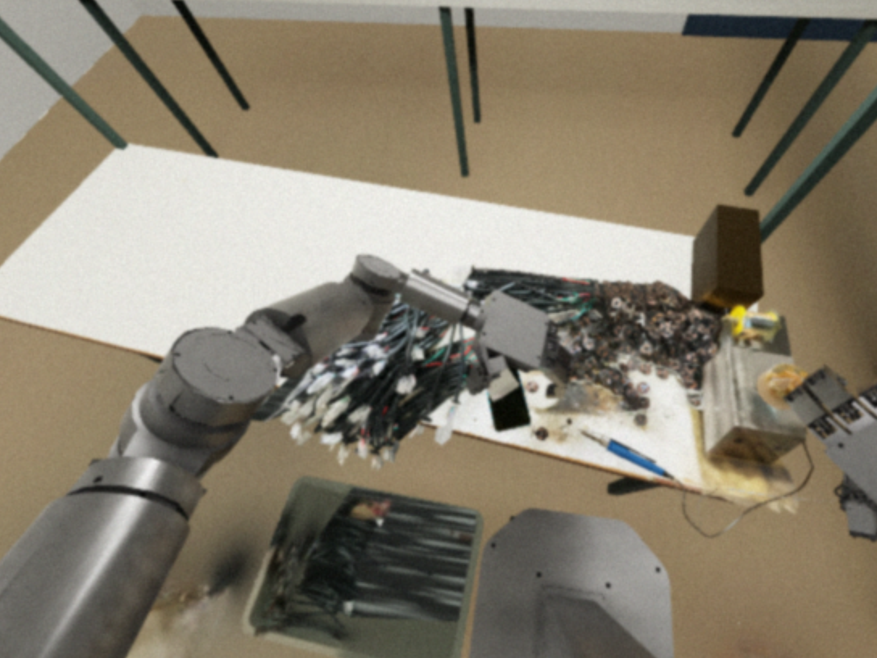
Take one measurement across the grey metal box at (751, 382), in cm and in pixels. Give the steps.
Real size ≈ 27.1 cm
Edges: (748, 311), (756, 462)
Apparent size = √((756 − 748)² + (462 − 311)²) = 151 px
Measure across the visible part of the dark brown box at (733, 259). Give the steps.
Real size ≈ 14.7 cm
Edges: (691, 259), (762, 259)
Apparent size = 762 − 691 = 71 px
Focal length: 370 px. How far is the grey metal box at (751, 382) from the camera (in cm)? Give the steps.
Distance from the camera = focal length × real size / apparent size = 370 × 27.1 / 151 = 66.4 cm
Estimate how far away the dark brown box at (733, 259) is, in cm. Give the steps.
Distance from the camera = focal length × real size / apparent size = 370 × 14.7 / 71 = 76.6 cm
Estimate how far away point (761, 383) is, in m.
0.626
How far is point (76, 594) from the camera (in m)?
0.192
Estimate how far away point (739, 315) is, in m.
0.668
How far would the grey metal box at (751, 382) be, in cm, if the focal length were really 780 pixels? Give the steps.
Distance from the camera = focal length × real size / apparent size = 780 × 27.1 / 151 = 140.0 cm
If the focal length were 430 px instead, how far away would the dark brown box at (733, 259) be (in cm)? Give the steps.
Distance from the camera = focal length × real size / apparent size = 430 × 14.7 / 71 = 89.0 cm
